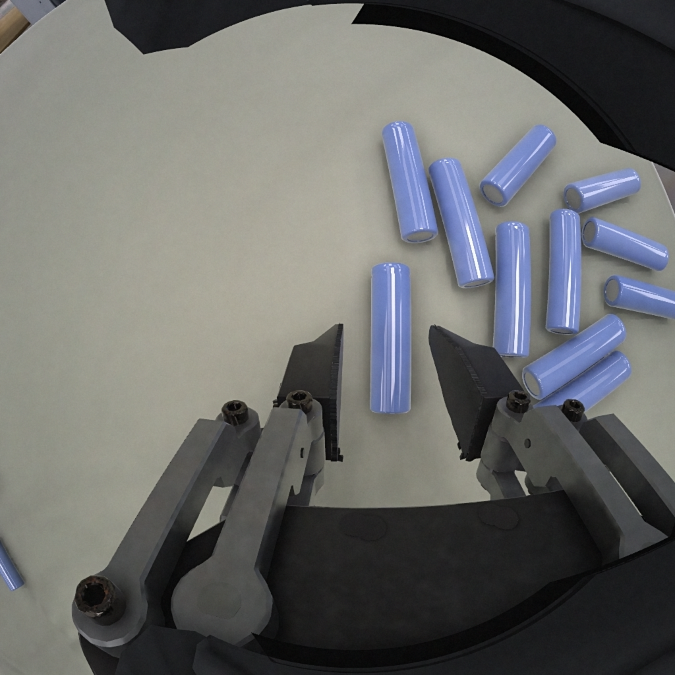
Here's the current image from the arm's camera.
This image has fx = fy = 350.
please estimate depth for the light blue battery at column 390, row 365
No need to be exact. Don't use digits.
Answer: Fourteen centimetres
Distance of the surface at column 190, row 467 from the lens? No need to be exact. Don't use digits.
Answer: Four centimetres
what depth is the surface at column 557, row 231 at
No need to be exact. Don't use digits.
Answer: Fifteen centimetres
